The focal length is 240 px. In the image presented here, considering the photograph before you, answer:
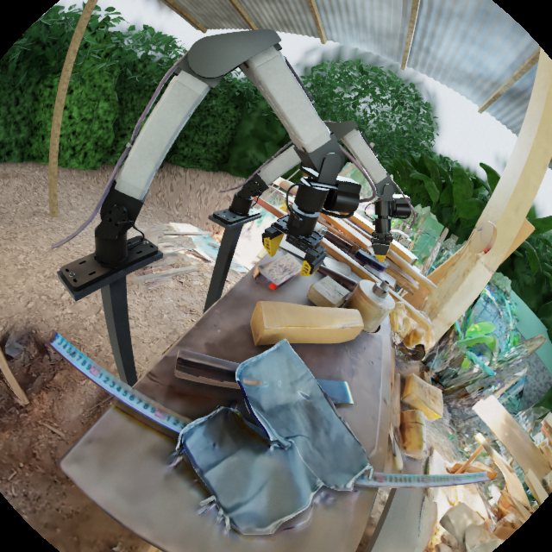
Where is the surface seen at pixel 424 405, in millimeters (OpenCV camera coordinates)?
(359, 314, 447)

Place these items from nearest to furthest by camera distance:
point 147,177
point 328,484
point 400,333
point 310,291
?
point 328,484 < point 147,177 < point 310,291 < point 400,333

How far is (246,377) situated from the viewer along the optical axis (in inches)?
11.07

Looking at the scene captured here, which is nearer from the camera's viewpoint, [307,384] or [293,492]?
[293,492]

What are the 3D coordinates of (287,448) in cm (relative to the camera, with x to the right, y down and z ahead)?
(1.3, 19.8, 22.8)

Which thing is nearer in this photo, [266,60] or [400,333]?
[266,60]

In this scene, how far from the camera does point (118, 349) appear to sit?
488mm

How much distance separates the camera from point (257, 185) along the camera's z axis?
2.206 ft

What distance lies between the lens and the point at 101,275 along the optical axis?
33.3 centimetres

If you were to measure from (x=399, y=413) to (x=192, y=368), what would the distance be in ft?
1.53

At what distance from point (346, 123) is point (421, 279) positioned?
0.56 metres

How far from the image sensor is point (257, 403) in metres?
0.28

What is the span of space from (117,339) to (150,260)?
8.49 inches

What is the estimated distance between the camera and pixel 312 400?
0.998ft

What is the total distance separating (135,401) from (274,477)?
17.8 cm

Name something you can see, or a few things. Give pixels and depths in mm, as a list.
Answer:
- yellow wooden bar (297,324): 370 mm
- measuring ruler (141,405): 221 mm
- small wooden block (334,292): 517 mm
- long wooden plank (398,261): 799 mm
- blue-grey cloth rag (247,478): 191 mm
- rough block (272,272): 523 mm

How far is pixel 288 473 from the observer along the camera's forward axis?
0.667 feet

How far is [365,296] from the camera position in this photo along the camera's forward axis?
48.5 centimetres
